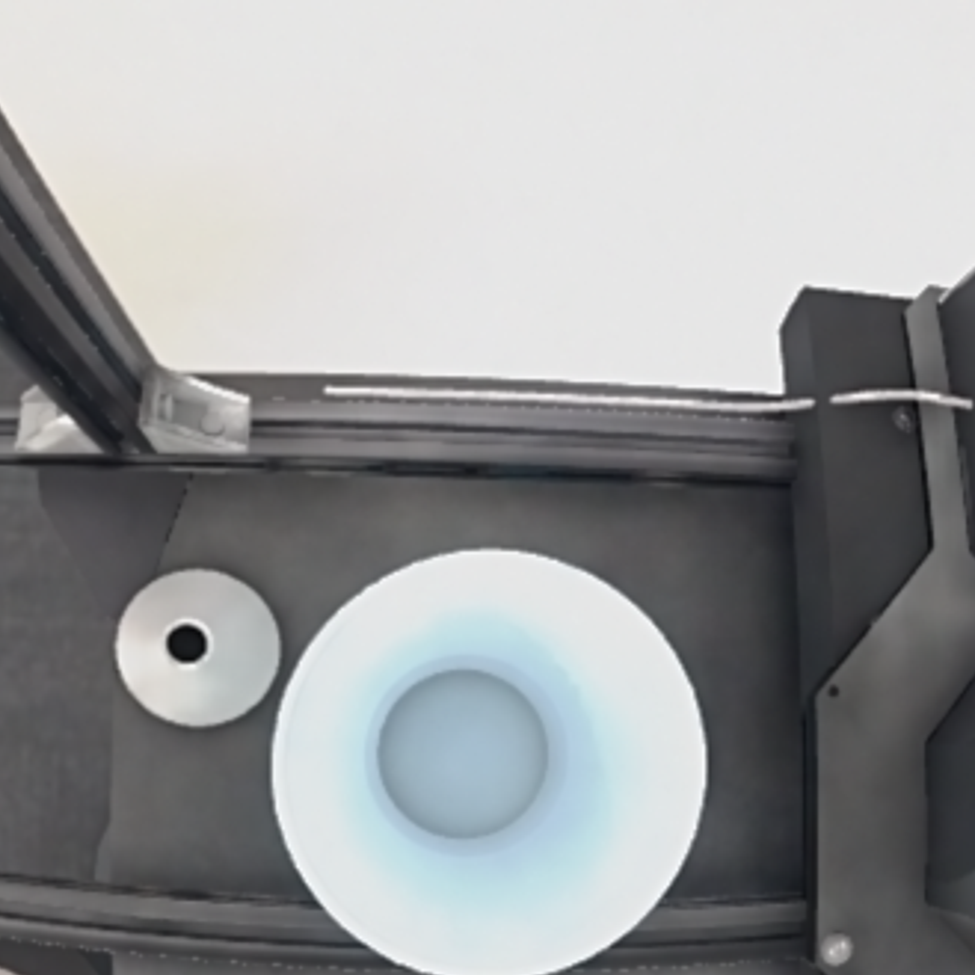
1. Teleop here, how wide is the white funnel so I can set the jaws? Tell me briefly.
My estimate is 5.3 centimeters.
